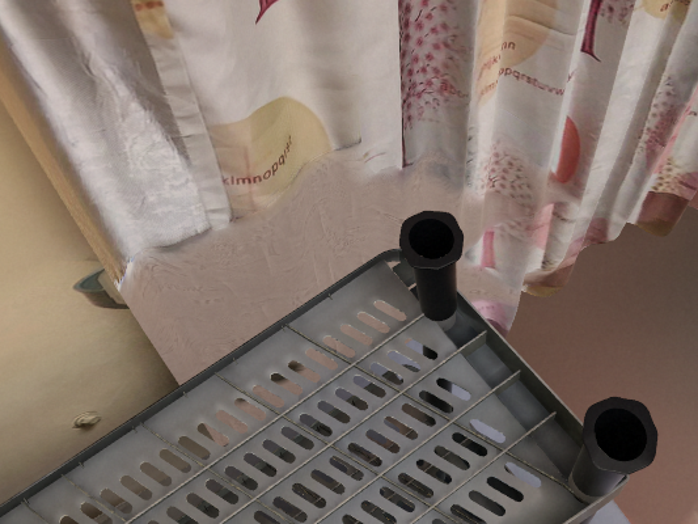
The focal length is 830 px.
Relative to the grey plastic shelf rack at <524, 421>, how far back does the spot at <386, 522> sit?
[A] 20.3 centimetres
[B] 39.6 centimetres

A

Relative to the black tube at <606, 444>, how far back does the spot at <507, 362> sit?
[A] 9.6 centimetres
[B] 4.2 centimetres
[C] 6.4 centimetres

A

Relative to the spot at <627, 413>, how far back does the spot at <341, 477> sit?
[A] 2.4 centimetres
[B] 5.2 centimetres
[C] 11.4 centimetres

C

